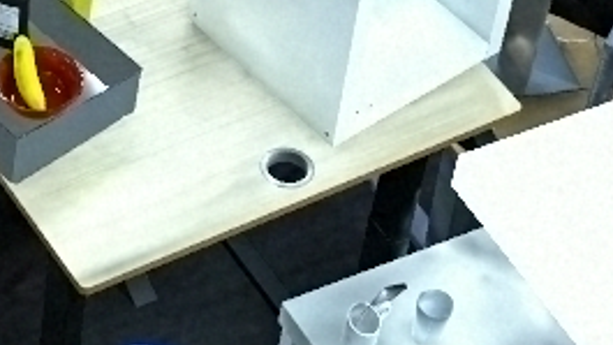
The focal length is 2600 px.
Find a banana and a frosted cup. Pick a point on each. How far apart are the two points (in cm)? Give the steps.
Banana: pixel (31, 93), depth ≈ 449.6 cm
Frosted cup: pixel (426, 313), depth ≈ 426.5 cm
Offset across the image ≈ 74.1 cm
Depth offset = 449.6 - 426.5 = 23.1 cm
Distance = √(offset across the image² + depth offset²) = √(74.1² + 23.1²) = 77.6 cm
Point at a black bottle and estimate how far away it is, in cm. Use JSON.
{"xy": [10, 10], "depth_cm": 455.6}
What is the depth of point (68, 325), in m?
4.648
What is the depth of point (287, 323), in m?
4.306
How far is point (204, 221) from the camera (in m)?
4.364
